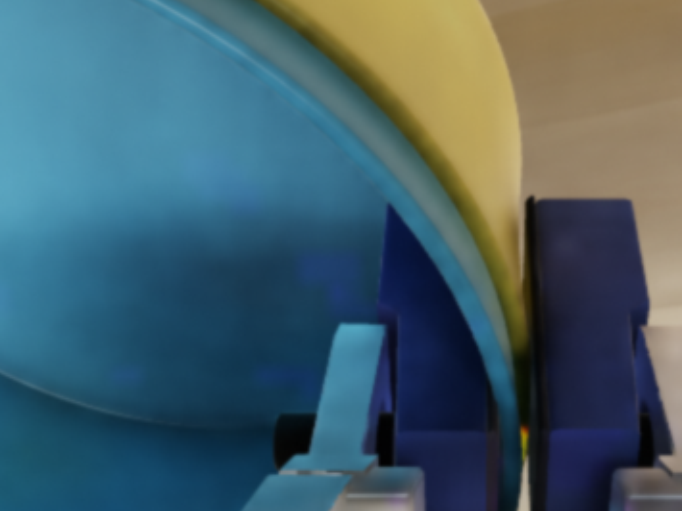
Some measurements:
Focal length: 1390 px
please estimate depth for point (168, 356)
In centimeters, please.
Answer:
20.3 cm
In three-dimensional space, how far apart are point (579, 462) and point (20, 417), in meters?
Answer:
0.106 m
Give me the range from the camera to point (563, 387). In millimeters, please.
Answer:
131 mm
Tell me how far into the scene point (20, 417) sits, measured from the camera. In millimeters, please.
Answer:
211 mm
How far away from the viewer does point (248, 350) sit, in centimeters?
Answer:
19.8 cm
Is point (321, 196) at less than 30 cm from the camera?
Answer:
Yes
